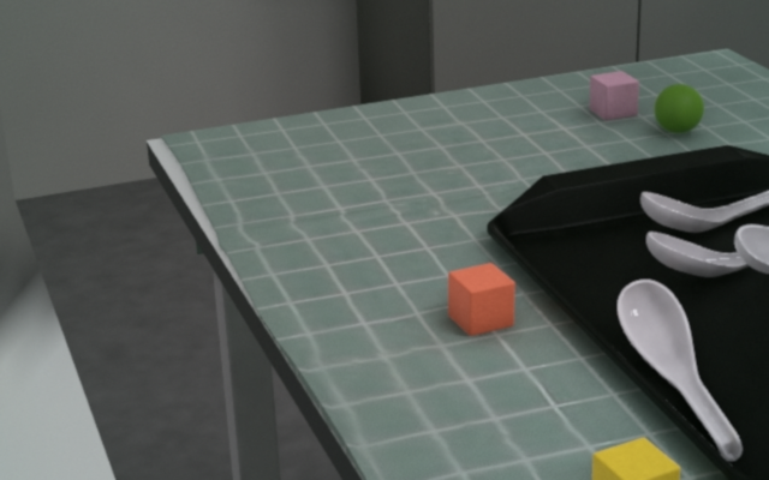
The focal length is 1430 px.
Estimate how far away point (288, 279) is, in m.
1.012
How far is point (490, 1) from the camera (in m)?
2.746
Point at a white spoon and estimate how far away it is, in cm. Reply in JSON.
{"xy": [716, 263], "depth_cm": 99.8}
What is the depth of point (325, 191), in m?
1.152
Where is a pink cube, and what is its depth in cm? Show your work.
Position in the image: (624, 90)
Endpoints: (590, 95), (638, 95)
Apparent size = 638 - 590 = 48 px
Real size ≈ 4.3 cm
Distance = focal length * real size / apparent size = 1430 * 4.3 / 48 = 128.1 cm
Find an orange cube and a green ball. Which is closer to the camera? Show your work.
Orange cube: at (475, 311), depth ≈ 91.9 cm
Green ball: at (675, 112), depth ≈ 121.7 cm
Compare the depths: 91.9 < 121.7
Answer: orange cube
